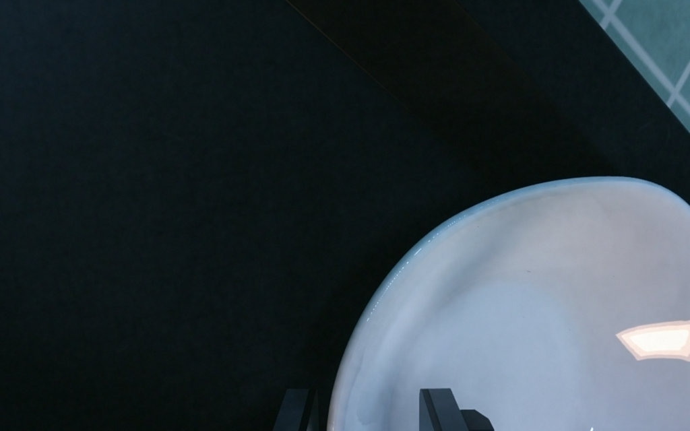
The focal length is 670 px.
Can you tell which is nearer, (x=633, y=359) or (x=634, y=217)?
(x=634, y=217)

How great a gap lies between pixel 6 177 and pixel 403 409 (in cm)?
11.1

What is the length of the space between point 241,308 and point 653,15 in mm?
160

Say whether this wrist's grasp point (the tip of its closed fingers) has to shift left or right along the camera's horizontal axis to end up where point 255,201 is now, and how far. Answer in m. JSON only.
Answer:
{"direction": "left", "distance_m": 0.026}

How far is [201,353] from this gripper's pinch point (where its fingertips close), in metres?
0.043

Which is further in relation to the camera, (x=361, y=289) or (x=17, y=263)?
(x=361, y=289)

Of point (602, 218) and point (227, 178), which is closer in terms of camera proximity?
point (227, 178)

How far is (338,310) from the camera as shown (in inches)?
6.67

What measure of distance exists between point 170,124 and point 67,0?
32 millimetres

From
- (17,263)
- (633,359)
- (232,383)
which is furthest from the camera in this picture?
(633,359)

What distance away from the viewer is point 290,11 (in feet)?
0.508

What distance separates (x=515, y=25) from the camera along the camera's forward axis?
0.498 ft

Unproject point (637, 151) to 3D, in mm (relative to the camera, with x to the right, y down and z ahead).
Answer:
(76, -17, 174)

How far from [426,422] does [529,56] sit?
0.086 m

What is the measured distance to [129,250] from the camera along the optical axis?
14.5cm

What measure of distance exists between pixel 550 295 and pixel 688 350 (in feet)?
0.143

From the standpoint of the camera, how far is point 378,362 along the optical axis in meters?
0.153

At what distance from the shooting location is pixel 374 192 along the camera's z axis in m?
0.170

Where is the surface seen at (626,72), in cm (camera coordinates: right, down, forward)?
(7.1, -3.6, 16.9)

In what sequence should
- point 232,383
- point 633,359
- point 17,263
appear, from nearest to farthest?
point 17,263
point 232,383
point 633,359

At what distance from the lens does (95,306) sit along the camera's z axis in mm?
143

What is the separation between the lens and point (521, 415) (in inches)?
7.73

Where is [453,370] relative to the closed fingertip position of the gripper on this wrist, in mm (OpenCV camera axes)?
(24, -8, 35)

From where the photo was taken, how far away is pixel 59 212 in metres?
0.138

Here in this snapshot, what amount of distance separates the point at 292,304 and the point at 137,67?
0.214 feet

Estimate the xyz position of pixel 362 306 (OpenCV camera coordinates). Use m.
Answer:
(0.004, 0.024, 0.172)
